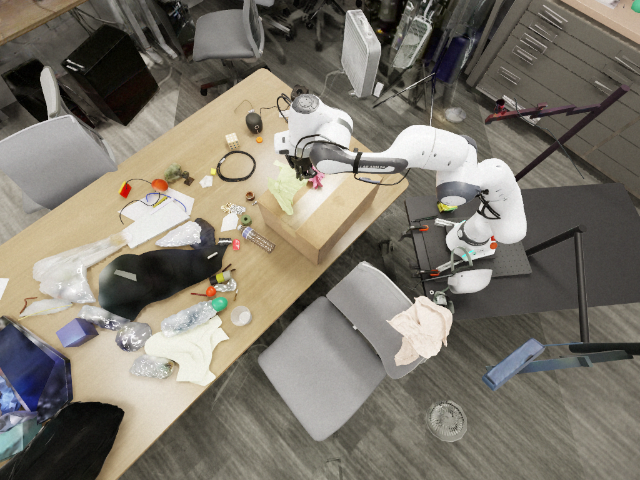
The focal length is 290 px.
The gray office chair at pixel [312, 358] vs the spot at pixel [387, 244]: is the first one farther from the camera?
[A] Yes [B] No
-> [B]
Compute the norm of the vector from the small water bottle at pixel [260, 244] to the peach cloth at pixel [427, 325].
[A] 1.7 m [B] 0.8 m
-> [B]
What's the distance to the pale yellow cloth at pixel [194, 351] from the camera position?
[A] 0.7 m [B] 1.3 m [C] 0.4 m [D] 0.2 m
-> [B]
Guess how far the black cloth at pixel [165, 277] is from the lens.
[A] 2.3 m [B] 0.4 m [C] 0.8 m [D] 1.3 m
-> [D]
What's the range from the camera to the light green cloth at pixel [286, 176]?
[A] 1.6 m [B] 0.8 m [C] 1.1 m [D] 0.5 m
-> [C]
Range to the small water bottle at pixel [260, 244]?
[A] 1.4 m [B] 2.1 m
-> [A]
